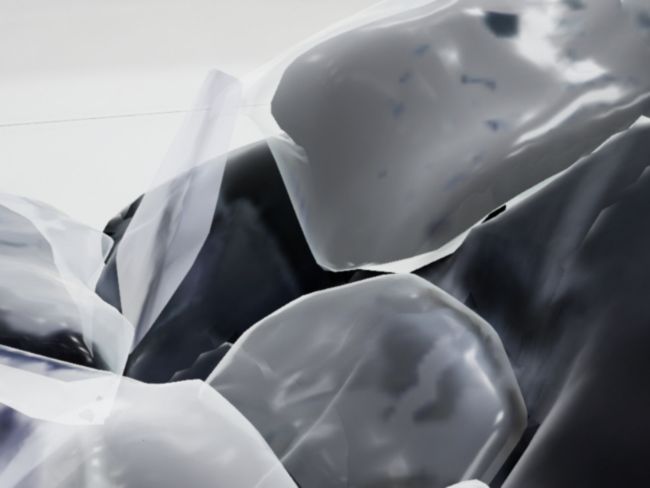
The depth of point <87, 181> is 22.1 in.
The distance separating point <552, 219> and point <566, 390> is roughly 1.4 in.
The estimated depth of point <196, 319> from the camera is 14.6 in.
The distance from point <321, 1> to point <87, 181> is 8.4 in.
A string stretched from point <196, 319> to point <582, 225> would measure 4.9 in.
